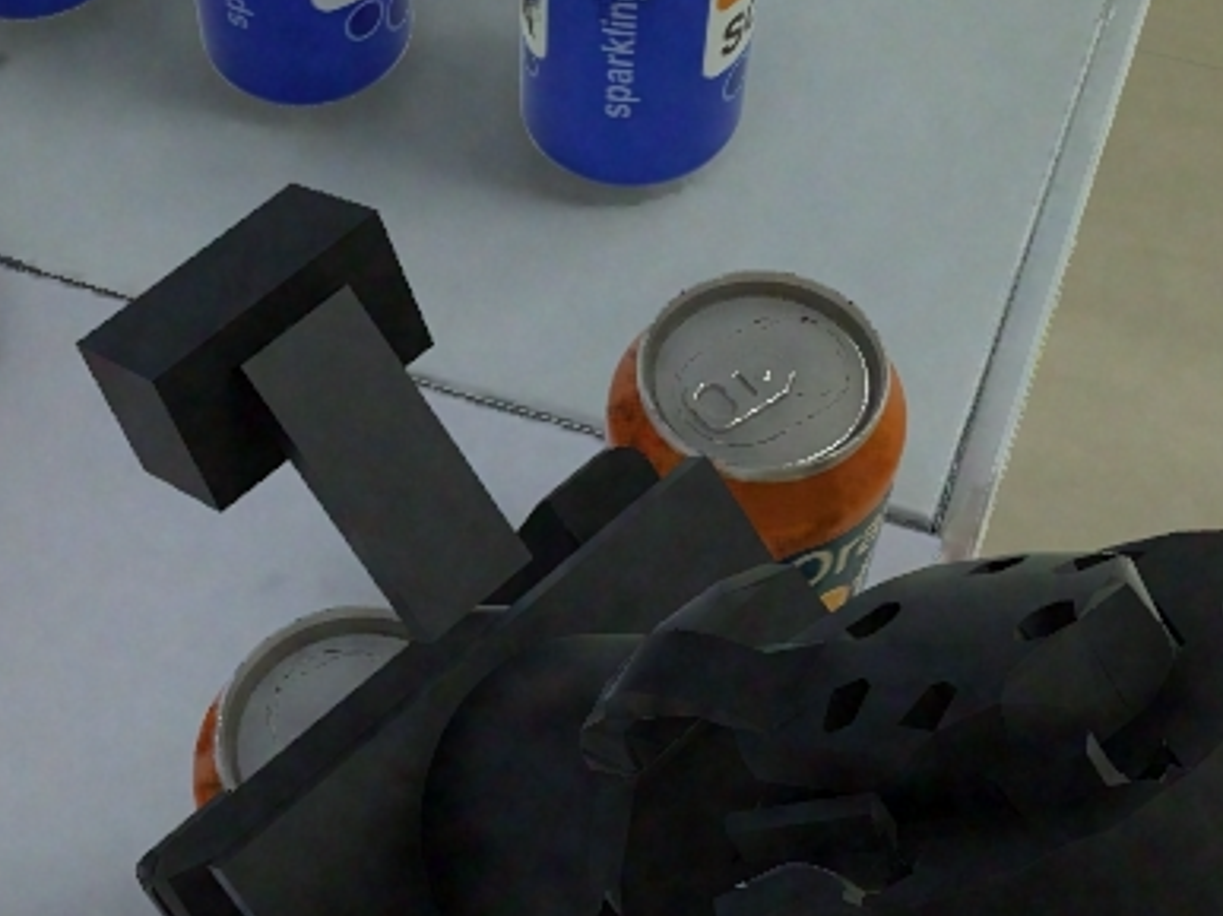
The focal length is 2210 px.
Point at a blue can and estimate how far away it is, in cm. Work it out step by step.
Location: (622, 33)
Endpoints: (519, 30), (753, 30)
Span in the image = 753 - 519 = 234 px
True span ~ 6.4 cm
Distance from the camera = focal length * true span / span in the image = 2210 * 6.4 / 234 = 60.4 cm
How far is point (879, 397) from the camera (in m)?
0.473
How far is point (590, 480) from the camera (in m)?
0.372
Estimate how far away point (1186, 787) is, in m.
0.193
